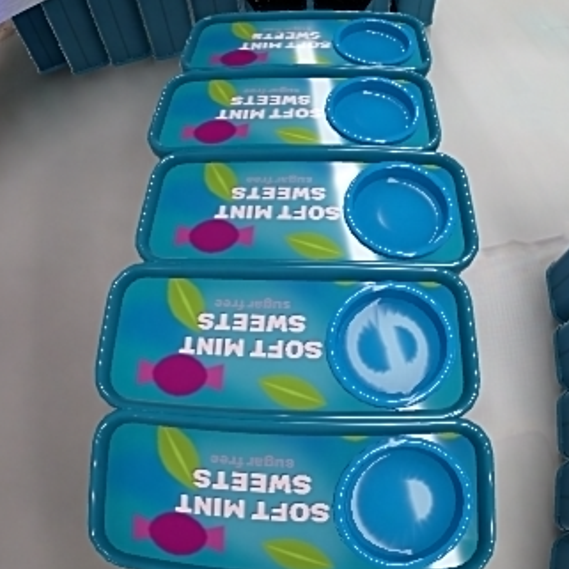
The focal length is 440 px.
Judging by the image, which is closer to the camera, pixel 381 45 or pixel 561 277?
pixel 381 45

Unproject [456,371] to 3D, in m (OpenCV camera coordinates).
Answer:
(0.037, 0.019, 0.089)

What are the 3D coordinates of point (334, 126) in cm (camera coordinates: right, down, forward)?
(1.3, -4.4, 11.7)

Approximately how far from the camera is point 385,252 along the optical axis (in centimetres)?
10.0

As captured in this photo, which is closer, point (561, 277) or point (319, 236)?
point (319, 236)

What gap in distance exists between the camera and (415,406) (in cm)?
8.7

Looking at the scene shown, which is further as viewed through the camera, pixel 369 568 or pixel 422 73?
pixel 422 73

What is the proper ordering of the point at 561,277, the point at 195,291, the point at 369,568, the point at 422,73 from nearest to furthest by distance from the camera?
the point at 369,568
the point at 195,291
the point at 422,73
the point at 561,277

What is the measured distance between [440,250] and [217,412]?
63mm

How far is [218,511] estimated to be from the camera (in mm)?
82

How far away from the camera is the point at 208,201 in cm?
11.1

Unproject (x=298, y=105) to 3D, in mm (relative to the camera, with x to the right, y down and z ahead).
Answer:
(4, -52, 123)

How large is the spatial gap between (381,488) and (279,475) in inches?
0.84

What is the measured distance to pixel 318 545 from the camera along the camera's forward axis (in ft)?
0.255

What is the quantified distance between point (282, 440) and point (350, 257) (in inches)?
1.73

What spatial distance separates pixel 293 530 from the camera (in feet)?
0.260

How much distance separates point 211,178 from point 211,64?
0.049 m

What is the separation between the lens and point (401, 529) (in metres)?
0.080

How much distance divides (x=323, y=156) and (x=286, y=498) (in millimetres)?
83

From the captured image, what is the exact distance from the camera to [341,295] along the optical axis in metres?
0.098

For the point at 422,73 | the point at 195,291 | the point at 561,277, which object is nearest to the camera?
the point at 195,291

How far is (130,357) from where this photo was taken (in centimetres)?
9.6

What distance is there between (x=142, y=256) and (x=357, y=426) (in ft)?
0.206
